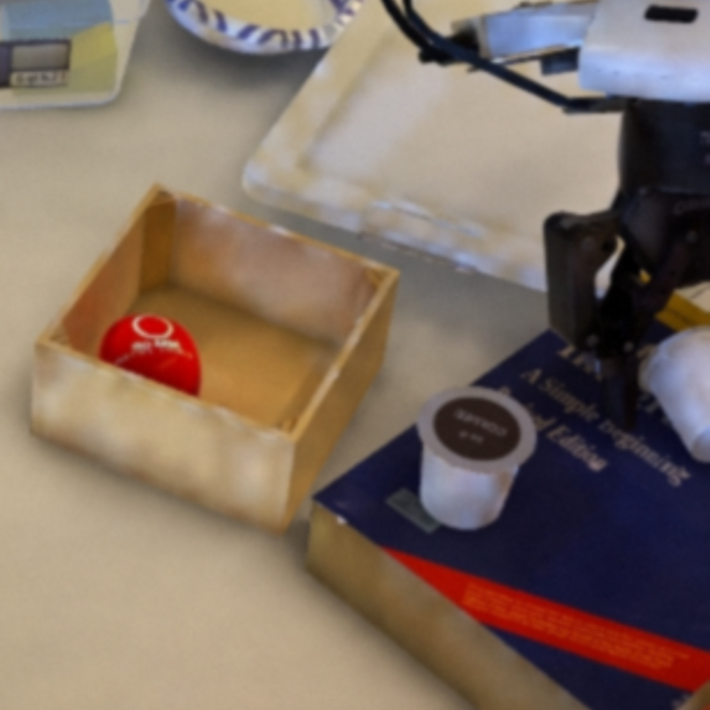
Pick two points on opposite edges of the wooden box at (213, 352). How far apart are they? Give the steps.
Actual size ≈ 14.9 cm
Endpoints: (71, 295), (355, 410)
Apparent size = sqrt((355 - 71)^2 + (410 - 295)^2) = 306 px
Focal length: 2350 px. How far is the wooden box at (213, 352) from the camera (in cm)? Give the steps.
Distance = focal length * actual size / apparent size = 2350 * 14.9 / 306 = 114.4 cm
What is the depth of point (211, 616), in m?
1.056
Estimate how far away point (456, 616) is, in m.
1.010
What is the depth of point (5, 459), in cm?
111.9
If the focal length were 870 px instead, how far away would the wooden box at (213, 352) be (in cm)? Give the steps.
Distance = focal length * actual size / apparent size = 870 * 14.9 / 306 = 42.4 cm
